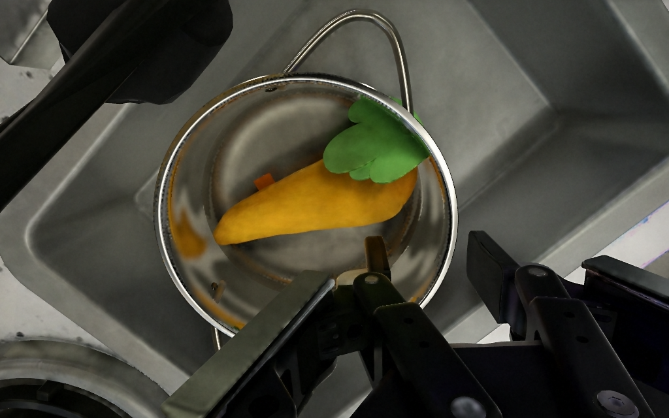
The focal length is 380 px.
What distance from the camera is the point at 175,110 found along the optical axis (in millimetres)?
178

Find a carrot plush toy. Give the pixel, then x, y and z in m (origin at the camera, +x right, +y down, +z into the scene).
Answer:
(351, 167), at (0.008, -0.018, 0.170)

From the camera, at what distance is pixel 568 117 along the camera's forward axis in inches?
7.98

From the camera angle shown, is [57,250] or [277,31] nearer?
[57,250]

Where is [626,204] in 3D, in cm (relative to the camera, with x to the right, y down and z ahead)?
(11.6, -0.2, 15.3)

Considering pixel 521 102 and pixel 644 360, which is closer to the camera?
pixel 644 360

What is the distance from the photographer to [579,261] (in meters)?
0.161

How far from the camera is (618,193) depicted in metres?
0.153

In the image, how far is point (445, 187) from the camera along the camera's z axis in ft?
0.518

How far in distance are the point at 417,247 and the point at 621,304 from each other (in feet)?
0.334

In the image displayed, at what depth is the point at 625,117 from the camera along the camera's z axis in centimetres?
16.8

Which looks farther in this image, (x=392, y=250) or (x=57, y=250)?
(x=392, y=250)

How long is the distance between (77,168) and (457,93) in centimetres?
18.1

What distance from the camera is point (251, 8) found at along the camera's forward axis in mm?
156

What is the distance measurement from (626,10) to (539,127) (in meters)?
0.083

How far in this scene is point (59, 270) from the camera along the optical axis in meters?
0.168

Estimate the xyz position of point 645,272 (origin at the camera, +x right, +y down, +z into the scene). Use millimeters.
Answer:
(87, 18, 107)

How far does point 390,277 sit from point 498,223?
0.302 ft
